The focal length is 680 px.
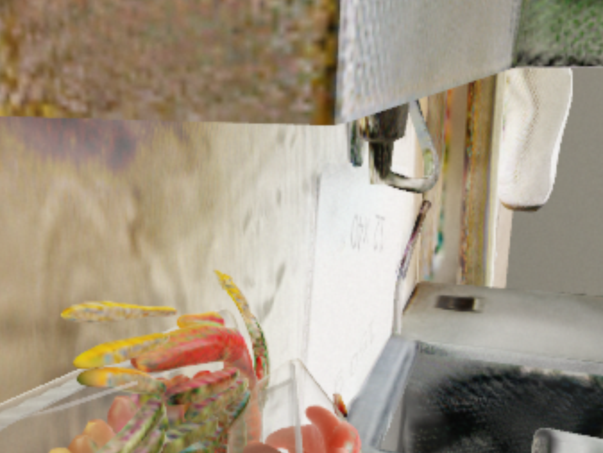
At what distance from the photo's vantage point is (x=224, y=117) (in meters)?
0.111

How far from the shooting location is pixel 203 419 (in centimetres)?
16.3

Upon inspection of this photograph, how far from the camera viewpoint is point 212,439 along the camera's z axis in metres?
0.166

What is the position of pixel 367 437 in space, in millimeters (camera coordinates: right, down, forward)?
(41, 133, 426)

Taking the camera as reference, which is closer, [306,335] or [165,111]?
[165,111]

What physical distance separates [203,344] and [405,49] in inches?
3.35

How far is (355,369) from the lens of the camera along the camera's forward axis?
456mm

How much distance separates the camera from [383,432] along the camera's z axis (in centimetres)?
43.7

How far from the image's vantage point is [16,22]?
120mm

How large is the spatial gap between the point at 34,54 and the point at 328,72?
0.055 meters

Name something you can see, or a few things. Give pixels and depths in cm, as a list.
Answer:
- cable connector (380, 153): 26.5 cm

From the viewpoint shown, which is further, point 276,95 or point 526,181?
point 526,181

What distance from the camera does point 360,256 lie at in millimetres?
441

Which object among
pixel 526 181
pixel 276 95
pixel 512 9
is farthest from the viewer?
pixel 526 181

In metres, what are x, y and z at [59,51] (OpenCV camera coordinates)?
(-0.043, -0.031, 0.119)

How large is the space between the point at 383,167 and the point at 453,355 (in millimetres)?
314

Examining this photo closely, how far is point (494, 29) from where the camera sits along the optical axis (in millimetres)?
198

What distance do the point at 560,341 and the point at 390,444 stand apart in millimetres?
155
